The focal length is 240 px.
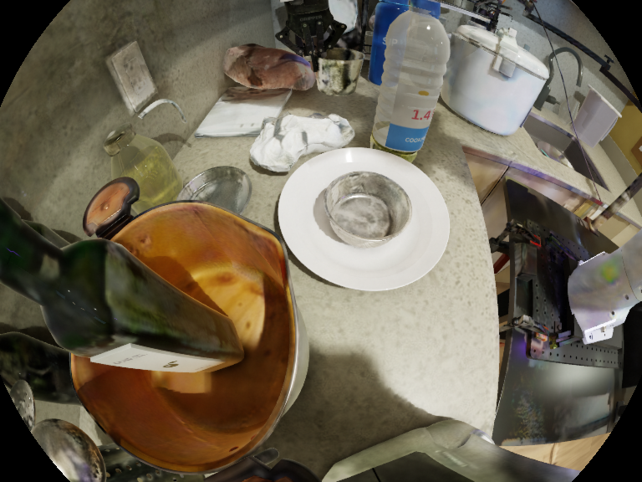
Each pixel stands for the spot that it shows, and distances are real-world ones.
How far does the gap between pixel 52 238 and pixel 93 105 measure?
0.667 feet

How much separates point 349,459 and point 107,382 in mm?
262

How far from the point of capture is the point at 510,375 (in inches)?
10.40

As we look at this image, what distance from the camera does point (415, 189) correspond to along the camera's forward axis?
1.109 feet

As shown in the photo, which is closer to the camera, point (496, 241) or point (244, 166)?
point (244, 166)

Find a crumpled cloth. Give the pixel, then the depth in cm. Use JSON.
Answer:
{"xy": [333, 132], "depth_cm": 36.9}

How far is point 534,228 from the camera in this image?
387 millimetres

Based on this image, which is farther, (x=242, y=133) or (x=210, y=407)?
(x=242, y=133)

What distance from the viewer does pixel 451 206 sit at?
351mm

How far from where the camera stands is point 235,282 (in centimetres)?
28.8

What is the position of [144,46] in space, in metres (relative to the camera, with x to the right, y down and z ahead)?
(-0.308, -0.339, 0.235)

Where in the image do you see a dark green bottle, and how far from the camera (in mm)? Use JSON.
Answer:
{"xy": [77, 280], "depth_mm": 64}

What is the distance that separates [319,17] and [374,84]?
1.069 feet

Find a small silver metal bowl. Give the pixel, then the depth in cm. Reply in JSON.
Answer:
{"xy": [370, 213], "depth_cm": 33.5}

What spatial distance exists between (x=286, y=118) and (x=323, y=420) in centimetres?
45.0

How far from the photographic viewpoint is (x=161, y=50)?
0.915 ft

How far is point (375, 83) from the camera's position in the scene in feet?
1.827

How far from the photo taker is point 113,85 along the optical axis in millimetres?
214

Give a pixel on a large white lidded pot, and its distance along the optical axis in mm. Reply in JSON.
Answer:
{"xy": [472, 84], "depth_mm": 396}

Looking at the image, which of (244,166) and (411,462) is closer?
(411,462)

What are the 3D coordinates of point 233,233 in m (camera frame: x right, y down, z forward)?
(-0.081, -0.007, 0.211)

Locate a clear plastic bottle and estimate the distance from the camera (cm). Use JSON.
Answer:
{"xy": [414, 102], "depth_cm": 27.4}

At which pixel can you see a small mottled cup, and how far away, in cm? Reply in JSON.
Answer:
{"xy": [341, 64], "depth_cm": 34.5}
